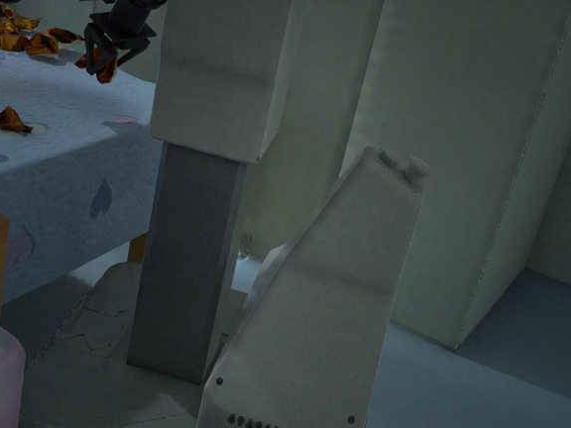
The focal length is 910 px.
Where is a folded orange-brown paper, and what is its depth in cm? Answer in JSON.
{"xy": [65, 35], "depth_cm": 179.8}
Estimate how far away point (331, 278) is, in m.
1.30
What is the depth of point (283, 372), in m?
1.22
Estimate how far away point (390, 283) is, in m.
1.29
